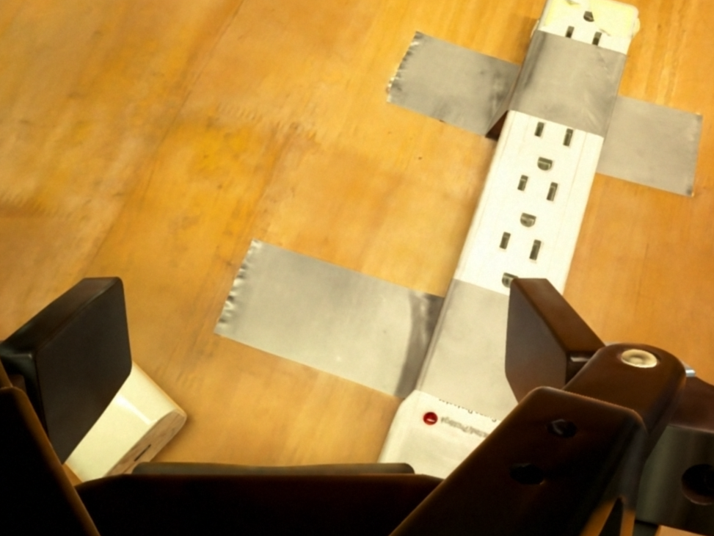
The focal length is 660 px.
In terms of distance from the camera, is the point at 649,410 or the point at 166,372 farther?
the point at 166,372

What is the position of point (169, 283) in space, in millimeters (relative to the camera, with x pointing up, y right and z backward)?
(-7, -84, -297)

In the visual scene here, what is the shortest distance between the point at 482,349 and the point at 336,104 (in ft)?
0.49

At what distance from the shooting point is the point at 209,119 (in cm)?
33.0

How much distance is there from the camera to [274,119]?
329 mm

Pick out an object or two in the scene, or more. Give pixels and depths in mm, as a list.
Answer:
- white power strip (508,223): 272 mm

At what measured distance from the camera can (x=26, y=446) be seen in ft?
0.20

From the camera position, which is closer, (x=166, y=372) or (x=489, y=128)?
(x=166, y=372)

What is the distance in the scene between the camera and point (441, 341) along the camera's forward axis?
0.25 m

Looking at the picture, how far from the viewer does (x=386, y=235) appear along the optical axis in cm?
30.3

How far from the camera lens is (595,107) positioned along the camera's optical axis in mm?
292

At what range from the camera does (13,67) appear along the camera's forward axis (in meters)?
0.35

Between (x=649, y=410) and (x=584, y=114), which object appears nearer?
(x=649, y=410)

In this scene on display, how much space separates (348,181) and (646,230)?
138mm

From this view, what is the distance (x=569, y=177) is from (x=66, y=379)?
227 millimetres

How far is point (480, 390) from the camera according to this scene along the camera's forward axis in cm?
24.7

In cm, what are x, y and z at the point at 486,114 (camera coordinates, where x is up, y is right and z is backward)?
(7.5, 6.4, -32.5)

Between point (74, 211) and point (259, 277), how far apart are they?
9.6 centimetres
